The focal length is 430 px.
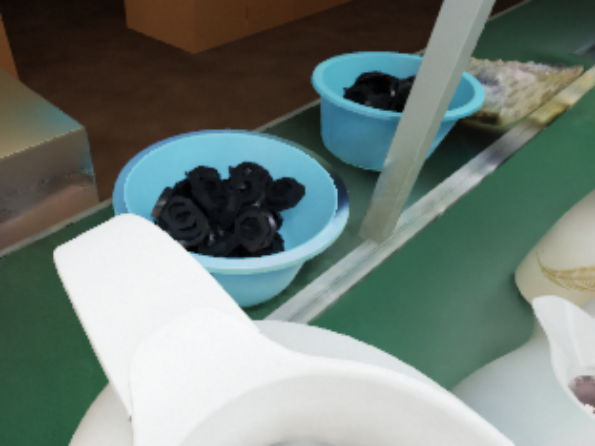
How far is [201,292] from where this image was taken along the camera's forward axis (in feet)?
0.284

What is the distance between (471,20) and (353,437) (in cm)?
52.2

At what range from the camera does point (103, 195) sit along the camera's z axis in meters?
1.816

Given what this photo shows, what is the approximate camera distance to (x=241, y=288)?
0.512 m

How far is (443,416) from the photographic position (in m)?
0.089

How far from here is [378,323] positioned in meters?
0.615

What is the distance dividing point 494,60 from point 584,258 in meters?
0.954

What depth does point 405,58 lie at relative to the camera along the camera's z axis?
0.982 metres

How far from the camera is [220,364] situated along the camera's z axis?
78mm

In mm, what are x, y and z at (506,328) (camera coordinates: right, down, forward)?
(239, 145, 654)

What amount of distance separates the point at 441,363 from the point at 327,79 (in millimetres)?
577

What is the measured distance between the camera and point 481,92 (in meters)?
0.874

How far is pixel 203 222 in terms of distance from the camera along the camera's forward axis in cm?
52.5

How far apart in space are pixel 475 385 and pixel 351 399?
1.167 feet

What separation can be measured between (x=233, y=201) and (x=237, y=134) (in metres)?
0.167

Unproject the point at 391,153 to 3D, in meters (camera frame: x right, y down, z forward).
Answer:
(0.097, -0.087, 0.645)

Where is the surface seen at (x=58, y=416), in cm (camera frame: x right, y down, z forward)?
(-27.3, 21.9, 40.1)
